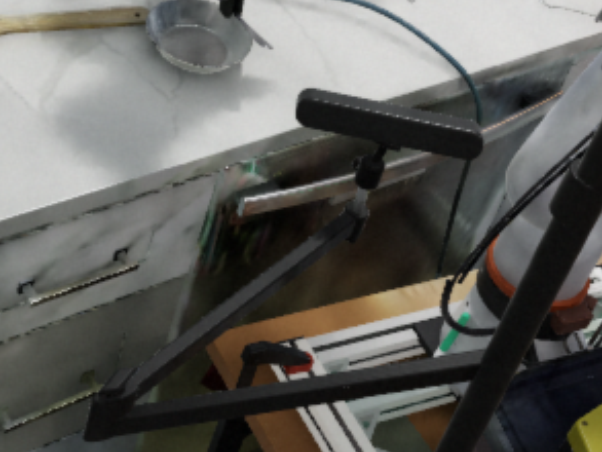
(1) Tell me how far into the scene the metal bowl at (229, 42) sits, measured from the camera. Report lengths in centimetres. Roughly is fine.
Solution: 182 cm
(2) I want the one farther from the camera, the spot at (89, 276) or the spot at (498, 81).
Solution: the spot at (498, 81)
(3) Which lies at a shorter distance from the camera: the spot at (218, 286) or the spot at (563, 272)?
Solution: the spot at (563, 272)
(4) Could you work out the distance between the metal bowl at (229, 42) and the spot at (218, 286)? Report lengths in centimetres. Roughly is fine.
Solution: 33 cm
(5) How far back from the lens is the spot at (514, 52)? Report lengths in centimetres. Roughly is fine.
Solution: 196 cm
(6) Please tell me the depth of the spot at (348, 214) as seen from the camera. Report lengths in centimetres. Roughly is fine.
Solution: 143 cm
